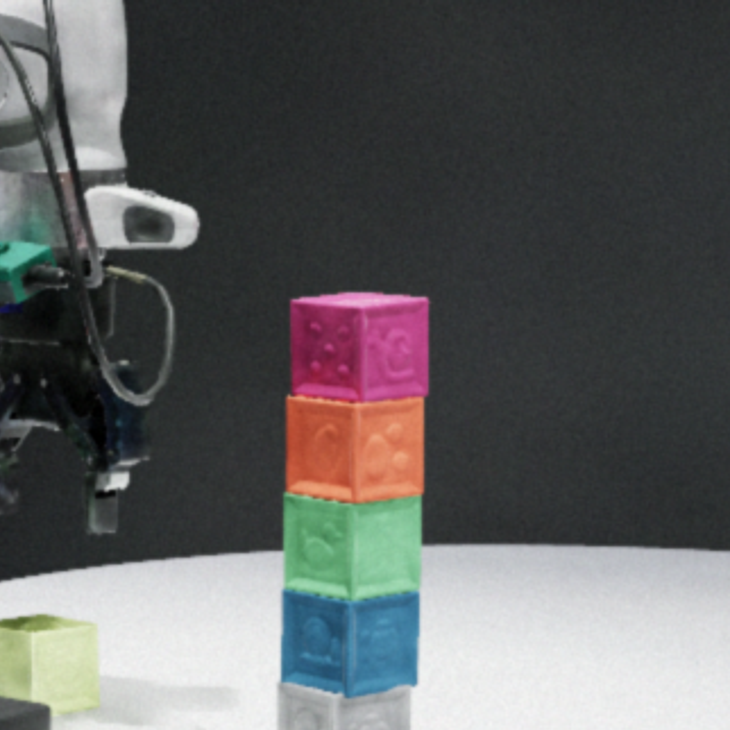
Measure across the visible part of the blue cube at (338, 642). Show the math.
True size ≈ 7.6 cm
Edge pixels: (281, 642), (418, 642)
Apparent size = 418 - 281 = 137 px
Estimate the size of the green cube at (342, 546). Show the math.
True size ≈ 7.6 cm
Edge pixels: (283, 546), (421, 546)
Apparent size = 421 - 283 = 138 px
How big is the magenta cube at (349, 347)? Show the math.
True size ≈ 7.5 cm
Edge pixels: (290, 347), (427, 347)
Apparent size = 427 - 290 = 137 px
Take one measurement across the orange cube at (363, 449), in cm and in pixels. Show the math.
True size ≈ 7.4 cm
Edge pixels: (288, 448), (423, 450)
Apparent size = sqrt((423 - 288)^2 + (450 - 448)^2) = 135 px
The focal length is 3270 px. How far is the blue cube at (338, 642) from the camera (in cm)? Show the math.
Distance from the camera = focal length * true size / apparent size = 3270 * 7.6 / 137 = 181.4 cm
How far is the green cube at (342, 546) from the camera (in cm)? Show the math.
Distance from the camera = focal length * true size / apparent size = 3270 * 7.6 / 138 = 180.1 cm
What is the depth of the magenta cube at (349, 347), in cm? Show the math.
Distance from the camera = focal length * true size / apparent size = 3270 * 7.5 / 137 = 179.0 cm
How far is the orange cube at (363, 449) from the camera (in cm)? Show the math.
Distance from the camera = focal length * true size / apparent size = 3270 * 7.4 / 135 = 179.2 cm
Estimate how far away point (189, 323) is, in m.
3.188
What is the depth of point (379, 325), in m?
1.757
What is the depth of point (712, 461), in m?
2.828
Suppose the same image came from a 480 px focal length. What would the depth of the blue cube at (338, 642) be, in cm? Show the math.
Distance from the camera = focal length * true size / apparent size = 480 * 7.6 / 137 = 26.6 cm
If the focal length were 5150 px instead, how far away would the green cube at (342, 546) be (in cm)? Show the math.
Distance from the camera = focal length * true size / apparent size = 5150 * 7.6 / 138 = 283.6 cm
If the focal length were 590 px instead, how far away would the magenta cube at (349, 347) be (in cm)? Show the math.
Distance from the camera = focal length * true size / apparent size = 590 * 7.5 / 137 = 32.3 cm
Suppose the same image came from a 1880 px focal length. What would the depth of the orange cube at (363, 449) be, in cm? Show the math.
Distance from the camera = focal length * true size / apparent size = 1880 * 7.4 / 135 = 103.1 cm
